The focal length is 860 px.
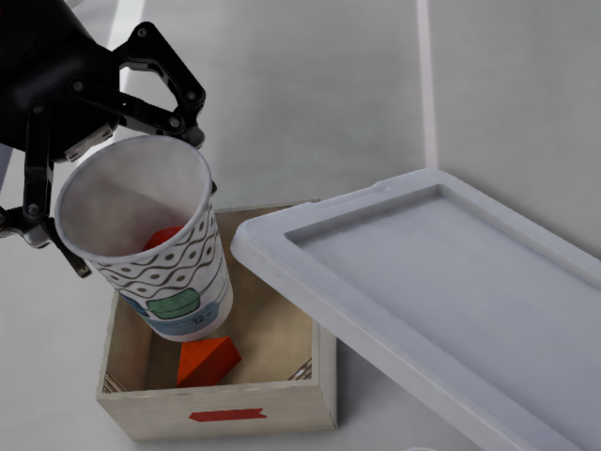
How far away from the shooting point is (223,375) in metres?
0.558

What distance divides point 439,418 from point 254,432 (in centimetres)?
11.3

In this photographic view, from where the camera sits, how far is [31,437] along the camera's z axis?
1.856 ft

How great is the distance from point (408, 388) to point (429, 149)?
275 mm

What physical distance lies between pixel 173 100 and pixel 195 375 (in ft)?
0.920

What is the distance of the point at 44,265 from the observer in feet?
2.130

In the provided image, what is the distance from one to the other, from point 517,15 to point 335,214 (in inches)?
11.84

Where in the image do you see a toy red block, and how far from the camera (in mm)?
[192, 371], 530 mm

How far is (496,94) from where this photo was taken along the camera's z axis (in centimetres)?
66.3

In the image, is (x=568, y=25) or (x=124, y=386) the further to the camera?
(x=568, y=25)

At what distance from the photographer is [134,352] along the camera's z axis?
21.91 inches

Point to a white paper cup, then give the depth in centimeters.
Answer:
[164,295], 49.1 centimeters

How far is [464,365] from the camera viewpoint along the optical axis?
1.349ft

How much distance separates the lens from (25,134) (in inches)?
19.15

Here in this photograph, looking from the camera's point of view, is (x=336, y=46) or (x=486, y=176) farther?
(x=336, y=46)

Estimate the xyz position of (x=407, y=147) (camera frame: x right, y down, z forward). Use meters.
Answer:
(0.080, -0.059, 0.649)

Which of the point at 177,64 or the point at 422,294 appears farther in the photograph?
the point at 177,64

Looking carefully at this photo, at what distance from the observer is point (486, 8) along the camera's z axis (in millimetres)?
720

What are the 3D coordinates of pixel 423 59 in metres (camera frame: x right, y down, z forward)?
(0.100, -0.134, 0.700)
